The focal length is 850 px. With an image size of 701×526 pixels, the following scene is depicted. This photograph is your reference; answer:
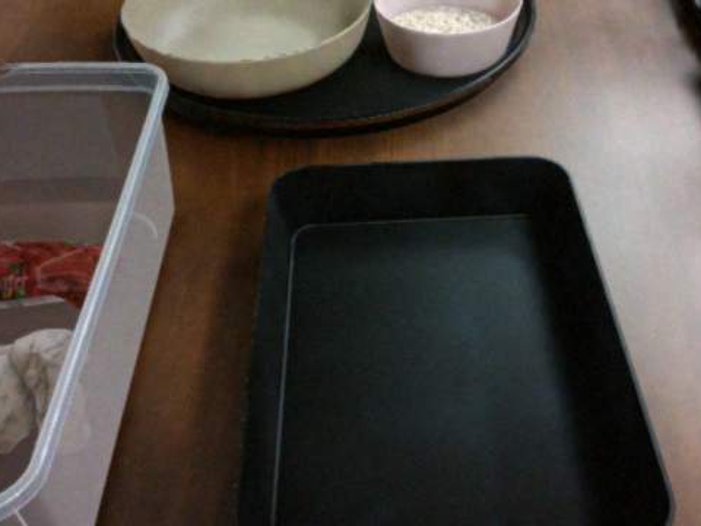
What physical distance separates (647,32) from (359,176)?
34.6 cm

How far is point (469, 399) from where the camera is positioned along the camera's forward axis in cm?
44.8

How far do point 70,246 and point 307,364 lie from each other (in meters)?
0.170

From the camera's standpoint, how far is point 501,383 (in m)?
0.454

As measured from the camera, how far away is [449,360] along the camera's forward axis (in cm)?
46.8

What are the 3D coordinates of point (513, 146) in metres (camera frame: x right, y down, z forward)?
(0.119, -0.085, 0.616)

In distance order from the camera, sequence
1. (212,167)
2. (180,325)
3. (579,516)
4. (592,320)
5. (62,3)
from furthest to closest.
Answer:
(62,3) > (212,167) > (180,325) > (592,320) > (579,516)

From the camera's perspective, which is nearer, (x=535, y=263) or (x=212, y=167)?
(x=535, y=263)

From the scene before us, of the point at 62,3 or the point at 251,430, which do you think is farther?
the point at 62,3

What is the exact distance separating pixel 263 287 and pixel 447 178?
0.148m

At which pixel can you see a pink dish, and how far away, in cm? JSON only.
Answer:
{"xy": [415, 54], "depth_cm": 66.2}

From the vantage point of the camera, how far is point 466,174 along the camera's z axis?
53.6 cm

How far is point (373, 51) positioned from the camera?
28.27 inches

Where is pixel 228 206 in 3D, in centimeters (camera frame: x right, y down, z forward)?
(-8.3, -3.8, 58.4)

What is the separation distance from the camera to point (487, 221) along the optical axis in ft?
1.810

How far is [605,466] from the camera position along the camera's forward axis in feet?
1.352

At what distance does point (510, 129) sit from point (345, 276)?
0.197m

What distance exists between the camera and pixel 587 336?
0.461 m

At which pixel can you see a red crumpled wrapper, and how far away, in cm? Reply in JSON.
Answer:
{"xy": [13, 265], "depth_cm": 51.5}
